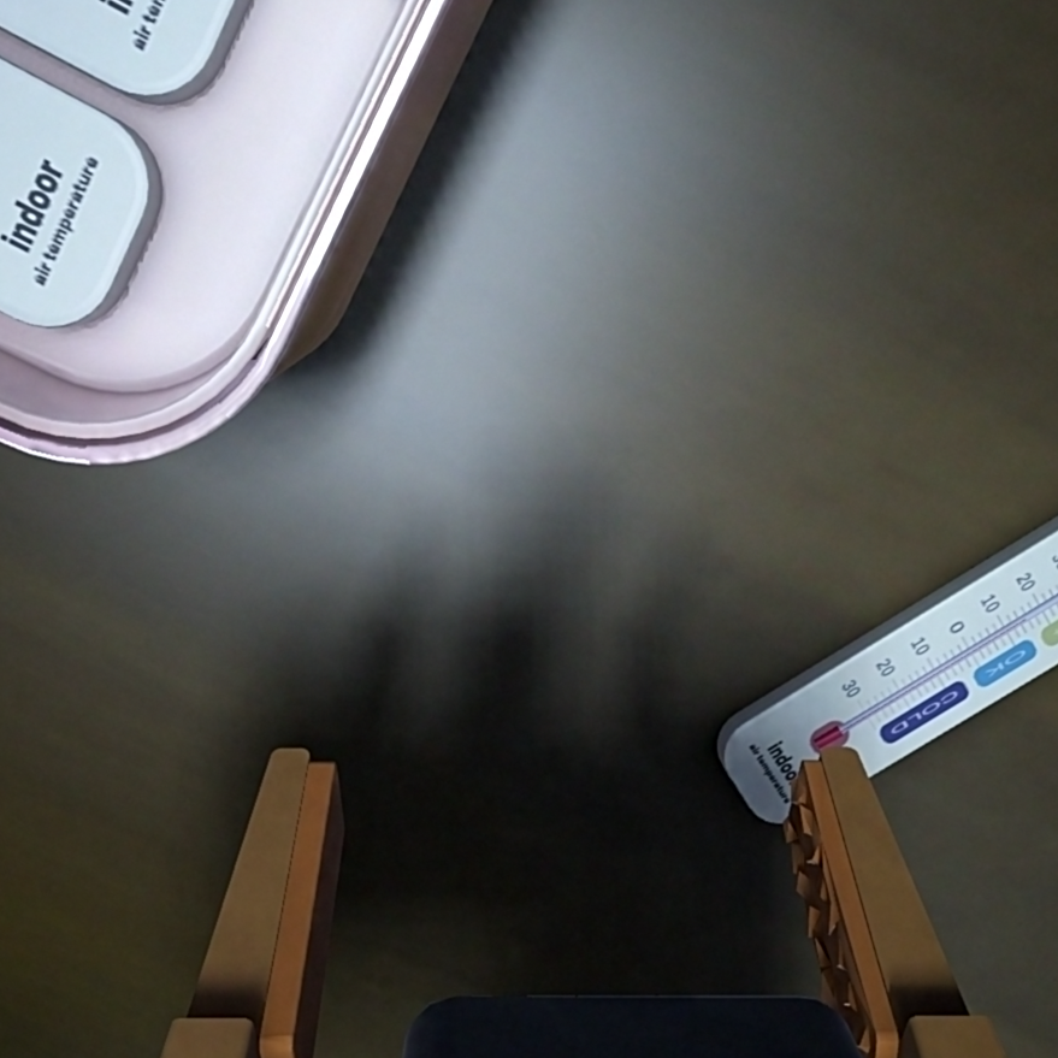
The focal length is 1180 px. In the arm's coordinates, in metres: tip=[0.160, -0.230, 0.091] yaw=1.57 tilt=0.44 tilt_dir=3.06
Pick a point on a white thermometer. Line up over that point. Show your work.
White thermometer: pixel (947, 684)
Spot straight below the gripper: (508, 531)
Offset right in the image ≈ 0.110 m
Offset up in the image ≈ -0.038 m
Image right, in the arm's axes = (cos(yaw), sin(yaw)) = (cos(1.57), sin(1.57)) = (0.001, 1.000)
Image up, in the arm's axes = (-sin(yaw), cos(yaw)) = (-1.000, 0.001)
Move = offset right * image right + offset up * image up = 0.110 * (0.001, 1.000) + (-0.038) * (-1.000, 0.001) = (0.038, 0.110) m
New position = tip + move = (0.160, -0.230) + (0.038, 0.110) = (0.198, -0.120) m
Length of the move = sqrt(0.038^2 + 0.110^2) = 0.116 m
Lined up already (within 0.02 m)? 0.116 >= 0.02, so no
